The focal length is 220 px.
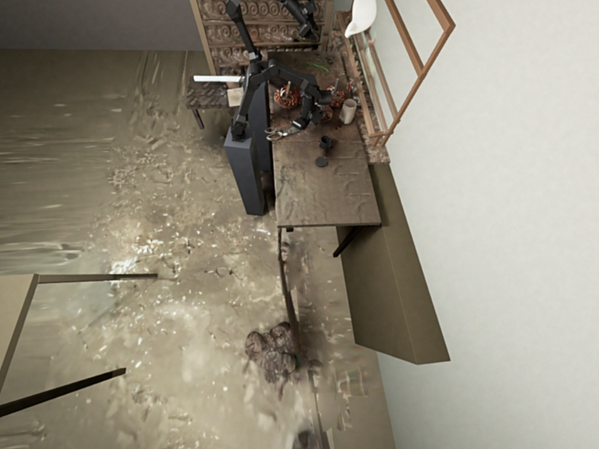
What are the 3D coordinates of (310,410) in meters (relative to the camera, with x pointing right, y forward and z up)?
(0.071, 1.485, -1.255)

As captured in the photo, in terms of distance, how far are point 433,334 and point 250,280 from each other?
127.0 cm

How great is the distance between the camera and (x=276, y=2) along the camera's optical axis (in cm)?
185.3

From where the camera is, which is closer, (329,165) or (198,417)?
(329,165)

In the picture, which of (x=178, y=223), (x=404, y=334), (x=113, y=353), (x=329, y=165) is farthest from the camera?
(x=178, y=223)

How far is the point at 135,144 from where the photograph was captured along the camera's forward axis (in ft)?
7.344

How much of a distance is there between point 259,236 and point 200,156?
107.1 centimetres

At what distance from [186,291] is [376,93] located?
6.301 feet

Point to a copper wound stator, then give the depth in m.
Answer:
[287,99], 1.327 m

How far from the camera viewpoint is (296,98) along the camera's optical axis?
4.396 ft

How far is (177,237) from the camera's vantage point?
192.2 cm

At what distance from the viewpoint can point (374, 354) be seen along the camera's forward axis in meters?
1.660

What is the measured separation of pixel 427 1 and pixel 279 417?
2.310m

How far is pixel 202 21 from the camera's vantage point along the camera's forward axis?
71.68 inches

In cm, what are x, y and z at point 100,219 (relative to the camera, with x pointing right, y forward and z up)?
(-172.2, 190.6, 4.1)

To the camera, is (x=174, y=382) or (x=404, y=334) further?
(x=174, y=382)

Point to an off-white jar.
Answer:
[350,104]

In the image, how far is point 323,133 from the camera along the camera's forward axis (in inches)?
51.27

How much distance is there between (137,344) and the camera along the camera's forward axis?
1578mm
